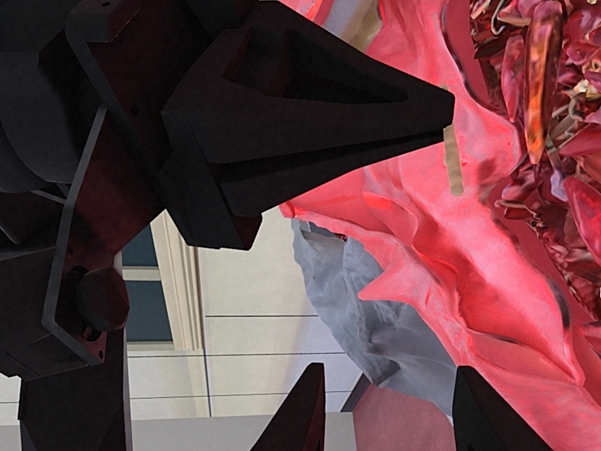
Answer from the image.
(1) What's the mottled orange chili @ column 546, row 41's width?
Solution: 19 mm
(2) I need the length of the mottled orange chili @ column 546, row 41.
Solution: 89 mm
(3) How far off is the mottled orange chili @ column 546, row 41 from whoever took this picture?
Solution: 278 mm
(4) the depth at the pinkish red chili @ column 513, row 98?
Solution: 311 mm
